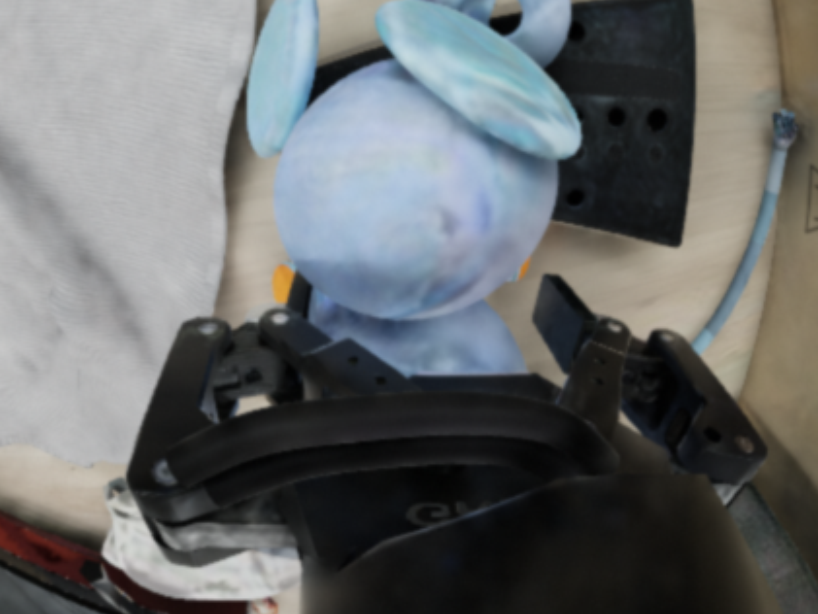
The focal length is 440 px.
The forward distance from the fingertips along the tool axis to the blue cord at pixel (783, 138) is 5.2 cm.
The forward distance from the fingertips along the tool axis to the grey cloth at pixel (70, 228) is 6.1 cm.
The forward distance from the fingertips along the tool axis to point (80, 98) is 6.5 cm.
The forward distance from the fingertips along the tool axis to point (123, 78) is 6.6 cm.
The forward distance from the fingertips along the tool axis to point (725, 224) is 6.7 cm.
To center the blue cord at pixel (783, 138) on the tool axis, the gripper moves 26.3 cm to the right and 7.7 cm up.
